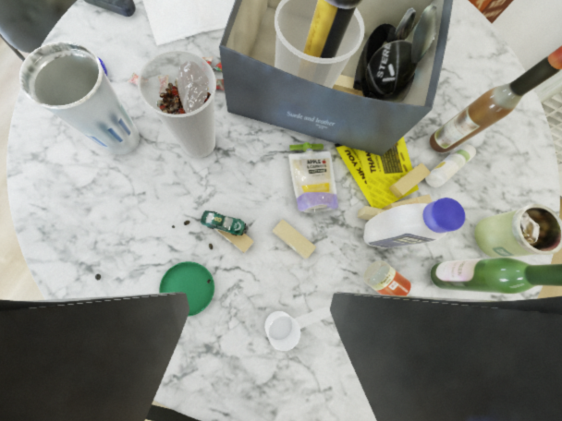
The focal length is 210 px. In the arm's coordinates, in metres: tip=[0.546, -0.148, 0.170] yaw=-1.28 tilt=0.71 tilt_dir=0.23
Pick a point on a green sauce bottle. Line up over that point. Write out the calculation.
Green sauce bottle: at (483, 280)
Spot straight below the gripper: (250, 284)
Gap right in the picture ≈ 0.314 m
Gap up in the picture ≈ 0.008 m
Picture right, in the arm's axes = (cos(yaw), sin(yaw)) = (cos(-1.28), sin(-1.28)) = (0.287, -0.958)
Picture up, in the arm's axes = (-sin(yaw), cos(yaw)) = (0.958, 0.287)
Move = gap right × picture right + gap up × picture up = 0.314 × (0.287, -0.958) + 0.008 × (0.958, 0.287) = (0.098, -0.299) m
Goal = tip + move = (0.546, -0.148) + (0.098, -0.299) = (0.644, -0.447) m
Distance to move = √(0.098² + (-0.299)²) = 0.315 m
Lined up before moving (within 0.02 m)? 0.315 ≥ 0.02, so no
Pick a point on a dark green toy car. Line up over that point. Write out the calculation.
Dark green toy car: at (208, 217)
Spot straight below the gripper: (250, 284)
Gap right in the picture ≈ -0.068 m
Gap up in the picture ≈ 0.105 m
Picture right, in the arm's axes = (cos(yaw), sin(yaw)) = (cos(-1.28), sin(-1.28)) = (0.287, -0.958)
Picture up, in the arm's axes = (-sin(yaw), cos(yaw)) = (0.958, 0.287)
Move = gap right × picture right + gap up × picture up = -0.068 × (0.287, -0.958) + 0.105 × (0.958, 0.287) = (0.081, 0.095) m
Goal = tip + move = (0.546, -0.148) + (0.081, 0.095) = (0.627, -0.053) m
Distance to move = √(0.081² + 0.095²) = 0.125 m
Lined up before moving (within 0.02 m)? 0.125 ≥ 0.02, so no
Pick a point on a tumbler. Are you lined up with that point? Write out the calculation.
Tumbler: at (83, 80)
Spot straight below the gripper: (250, 284)
Gap right in the picture ≈ -0.250 m
Gap up in the picture ≈ 0.296 m
Picture right, in the arm's axes = (cos(yaw), sin(yaw)) = (cos(-1.28), sin(-1.28)) = (0.287, -0.958)
Picture up, in the arm's axes = (-sin(yaw), cos(yaw)) = (0.958, 0.287)
Move = gap right × picture right + gap up × picture up = -0.250 × (0.287, -0.958) + 0.296 × (0.958, 0.287) = (0.212, 0.324) m
Goal = tip + move = (0.546, -0.148) + (0.212, 0.324) = (0.758, 0.176) m
Distance to move = √(0.212² + 0.324²) = 0.387 m
Lined up (within 0.02 m)? 0.387 ≥ 0.02, so no
